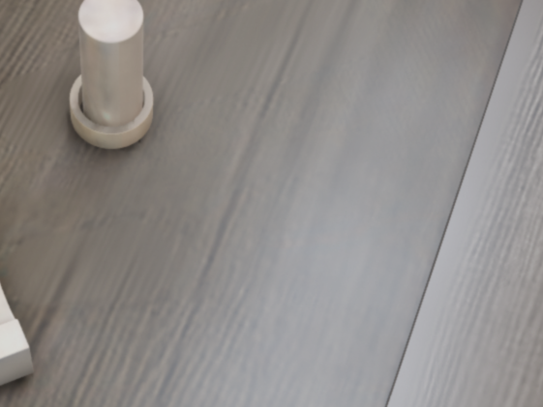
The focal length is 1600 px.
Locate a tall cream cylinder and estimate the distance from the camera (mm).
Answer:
[114,88], 750 mm

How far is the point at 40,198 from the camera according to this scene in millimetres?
776

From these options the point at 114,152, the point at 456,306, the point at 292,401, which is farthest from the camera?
the point at 114,152

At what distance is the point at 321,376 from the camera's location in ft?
2.442

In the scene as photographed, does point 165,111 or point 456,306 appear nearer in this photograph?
point 456,306

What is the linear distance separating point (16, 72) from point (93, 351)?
15.8cm

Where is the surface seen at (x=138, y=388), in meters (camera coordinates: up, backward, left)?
(-0.085, -0.735, 0.061)

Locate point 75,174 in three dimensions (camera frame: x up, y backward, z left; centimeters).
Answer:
(1.4, -78.4, 9.6)

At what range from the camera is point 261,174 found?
79.2cm

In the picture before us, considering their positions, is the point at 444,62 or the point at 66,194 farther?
the point at 444,62

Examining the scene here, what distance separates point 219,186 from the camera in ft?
2.582

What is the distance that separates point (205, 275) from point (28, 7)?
177 millimetres

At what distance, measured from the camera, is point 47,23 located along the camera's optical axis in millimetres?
824

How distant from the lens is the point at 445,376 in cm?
60.6

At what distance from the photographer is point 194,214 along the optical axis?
77.9 centimetres

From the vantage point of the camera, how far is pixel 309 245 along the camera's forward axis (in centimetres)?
77.6

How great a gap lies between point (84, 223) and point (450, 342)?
22.9 centimetres

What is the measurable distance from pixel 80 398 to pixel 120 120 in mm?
139
